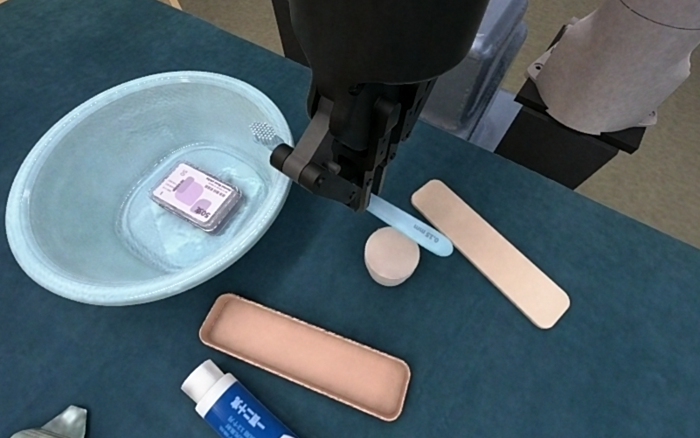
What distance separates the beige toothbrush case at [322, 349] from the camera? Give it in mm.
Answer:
313 millimeters
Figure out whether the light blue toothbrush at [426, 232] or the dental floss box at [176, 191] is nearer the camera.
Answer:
The light blue toothbrush
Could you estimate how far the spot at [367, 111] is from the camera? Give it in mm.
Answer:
136 millimeters
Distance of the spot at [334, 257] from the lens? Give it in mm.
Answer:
355 millimeters
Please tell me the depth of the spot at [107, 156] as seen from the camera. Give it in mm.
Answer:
371 millimeters
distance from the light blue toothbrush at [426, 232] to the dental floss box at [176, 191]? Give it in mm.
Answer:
290 millimeters
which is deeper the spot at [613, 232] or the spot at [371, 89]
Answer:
The spot at [613, 232]
